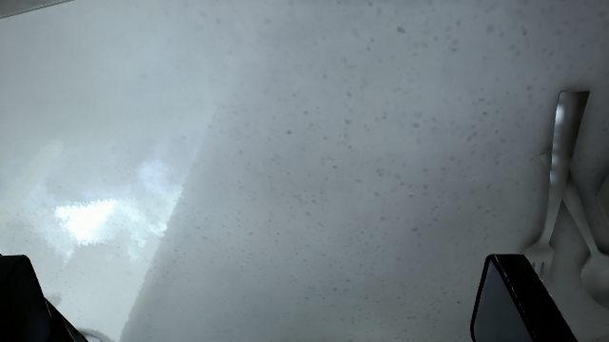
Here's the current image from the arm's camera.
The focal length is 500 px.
[request] Which way should you move, and how far in each direction, so you point directly at the spot at (605, 295)?
[reply] Slide 248 millimetres to the right and 214 millimetres down.
[request] Looking at this frame, how far are the fingertips from the silver utensil at (561, 146)?
[reply] 266 millimetres in a straight line.
[request] Compute the lateral displacement of the spot at (567, 114) from the center of the fingertips.
[reply] My estimate is 168 millimetres to the right.
